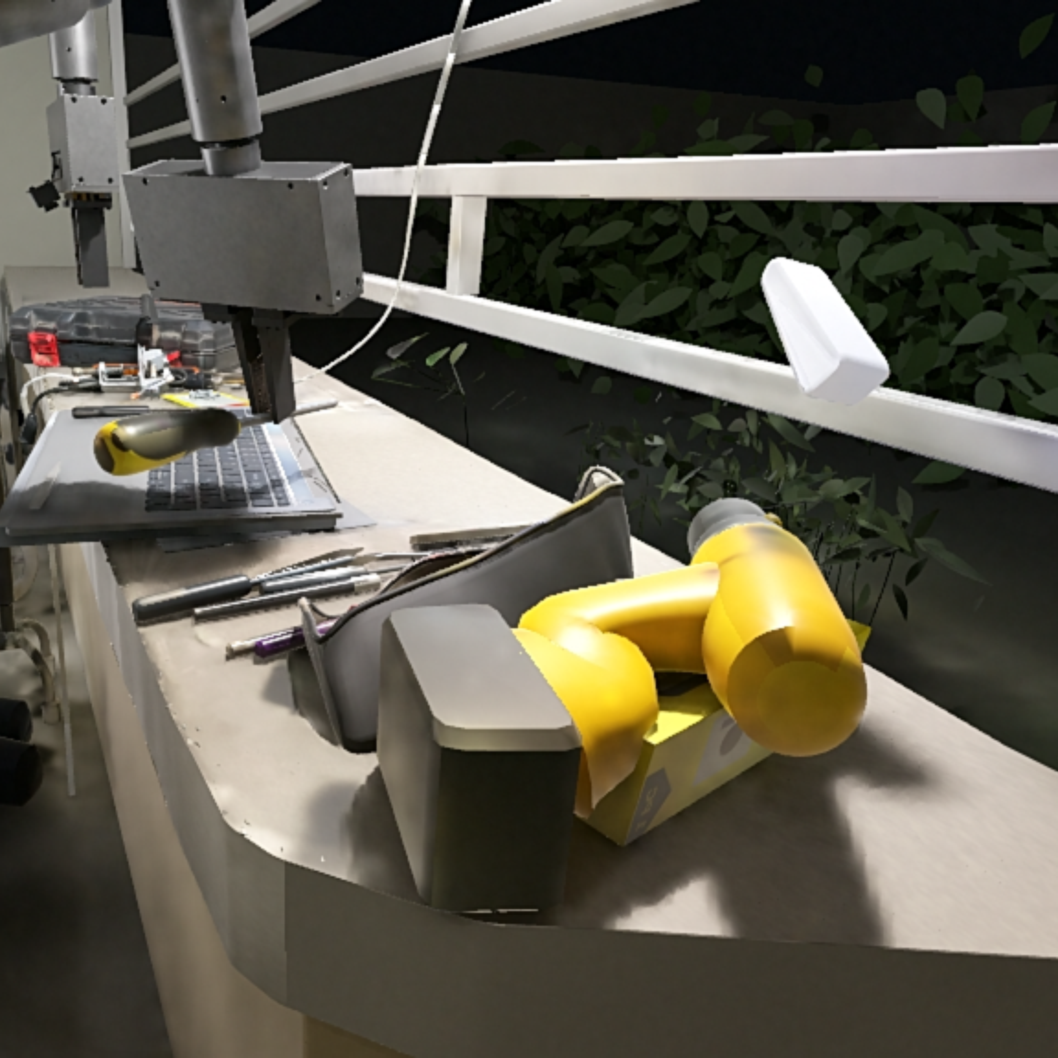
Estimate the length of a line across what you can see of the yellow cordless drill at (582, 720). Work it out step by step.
True span ≈ 17.2 cm
Edges: (387, 788), (850, 628)
Span in the image = √((850 − 387)² + (788 − 628)²) = 490 px
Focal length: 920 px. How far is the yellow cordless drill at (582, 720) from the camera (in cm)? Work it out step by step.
Distance = focal length × true span / span in the image = 920 × 17.2 / 490 = 32.3 cm
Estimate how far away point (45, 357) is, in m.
1.263
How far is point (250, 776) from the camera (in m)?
0.389
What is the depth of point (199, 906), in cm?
61.4
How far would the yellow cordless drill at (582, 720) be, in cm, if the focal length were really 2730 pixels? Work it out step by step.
Distance = focal length × true span / span in the image = 2730 × 17.2 / 490 = 95.8 cm
